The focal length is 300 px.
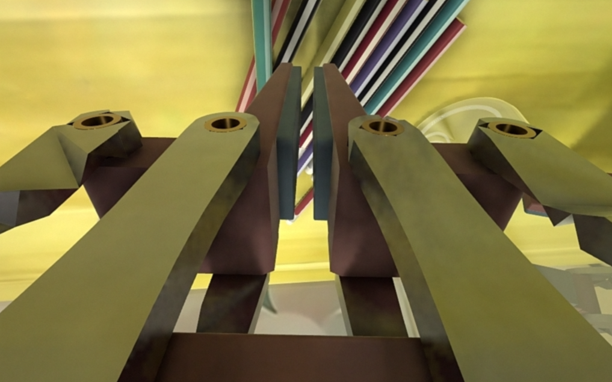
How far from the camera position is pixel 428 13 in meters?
0.12

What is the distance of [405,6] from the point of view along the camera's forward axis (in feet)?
0.40

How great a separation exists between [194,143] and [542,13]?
0.17 metres

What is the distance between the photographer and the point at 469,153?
1.81 inches

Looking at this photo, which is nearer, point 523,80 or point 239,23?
point 239,23

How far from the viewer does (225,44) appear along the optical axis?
0.14 metres

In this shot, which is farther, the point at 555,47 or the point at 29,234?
the point at 29,234

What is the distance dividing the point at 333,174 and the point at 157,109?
14.5 centimetres

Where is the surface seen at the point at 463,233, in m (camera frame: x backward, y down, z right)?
(-0.024, 0.003, 0.013)

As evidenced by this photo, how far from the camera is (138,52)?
0.443 feet

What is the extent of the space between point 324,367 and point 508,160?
3.3 centimetres

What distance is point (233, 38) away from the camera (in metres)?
0.13

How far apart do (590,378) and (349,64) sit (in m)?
0.14

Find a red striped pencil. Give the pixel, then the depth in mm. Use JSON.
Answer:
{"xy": [381, 20], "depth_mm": 124}

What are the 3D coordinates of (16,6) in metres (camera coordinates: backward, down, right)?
(-0.118, -0.074, -0.116)

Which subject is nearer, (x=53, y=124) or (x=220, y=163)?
(x=220, y=163)

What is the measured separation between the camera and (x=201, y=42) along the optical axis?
133 millimetres

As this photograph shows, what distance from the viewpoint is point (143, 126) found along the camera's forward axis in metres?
0.17
